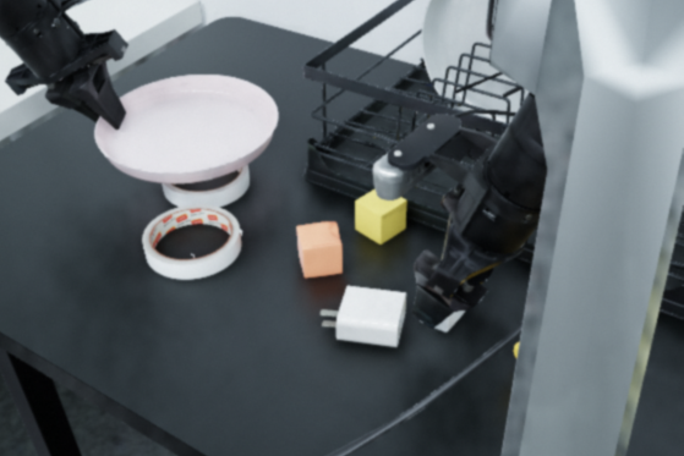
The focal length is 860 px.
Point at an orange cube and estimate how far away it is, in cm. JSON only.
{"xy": [319, 252], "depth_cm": 75.9}
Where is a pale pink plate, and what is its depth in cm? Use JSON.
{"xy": [180, 131], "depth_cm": 88.2}
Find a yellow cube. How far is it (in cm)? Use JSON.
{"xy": [387, 221], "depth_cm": 79.3}
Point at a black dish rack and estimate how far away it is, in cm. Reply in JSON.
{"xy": [399, 100], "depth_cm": 75.4}
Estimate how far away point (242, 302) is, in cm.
76.1
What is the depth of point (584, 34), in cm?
24.6
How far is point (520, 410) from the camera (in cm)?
29.5
